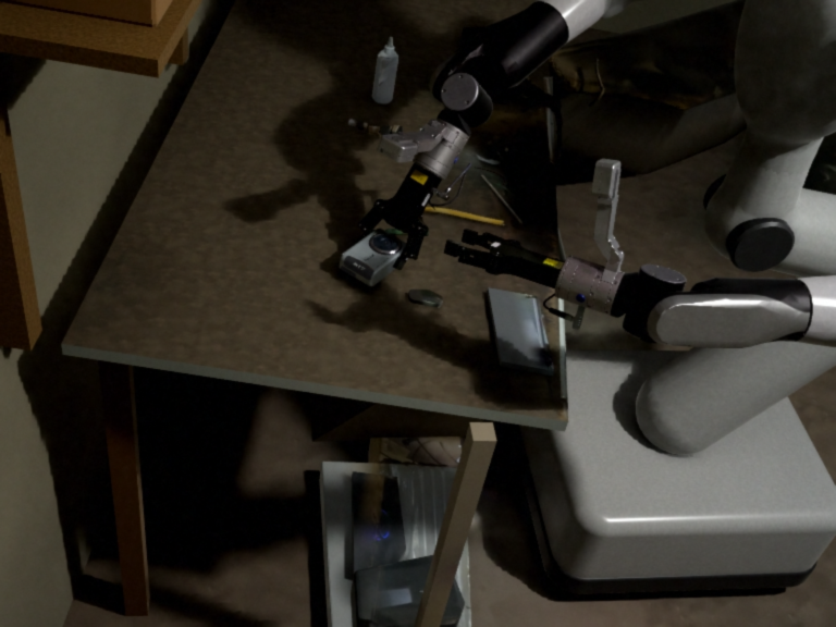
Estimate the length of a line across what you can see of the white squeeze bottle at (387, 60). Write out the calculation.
Real span ≈ 12.7 cm
Edge pixels: (381, 103), (391, 37)
Apparent span = √((391 − 381)² + (103 − 37)²) = 67 px
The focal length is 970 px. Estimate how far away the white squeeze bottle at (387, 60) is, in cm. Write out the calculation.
Distance from the camera = focal length × real span / apparent span = 970 × 12.7 / 67 = 183.9 cm
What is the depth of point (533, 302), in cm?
145.9
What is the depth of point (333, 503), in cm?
197.4
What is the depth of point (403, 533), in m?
1.909
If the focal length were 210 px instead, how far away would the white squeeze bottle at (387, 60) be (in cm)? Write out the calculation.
Distance from the camera = focal length × real span / apparent span = 210 × 12.7 / 67 = 39.8 cm
